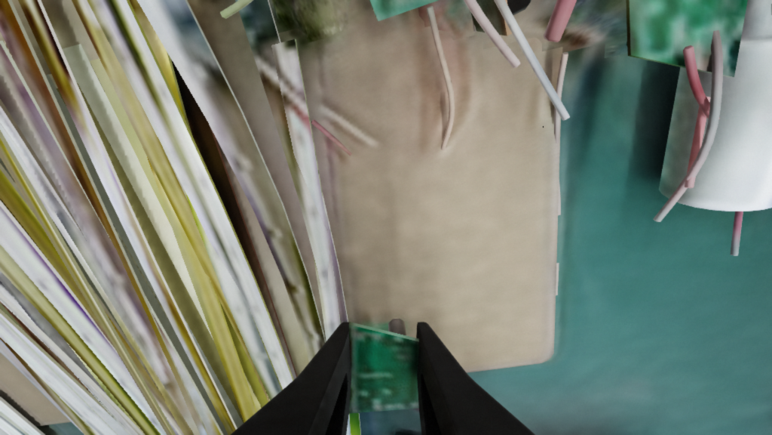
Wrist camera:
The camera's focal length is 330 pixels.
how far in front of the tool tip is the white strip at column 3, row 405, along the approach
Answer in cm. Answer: 2.7 cm
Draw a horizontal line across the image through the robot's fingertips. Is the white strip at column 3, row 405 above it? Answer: no
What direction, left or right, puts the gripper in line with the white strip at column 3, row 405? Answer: left
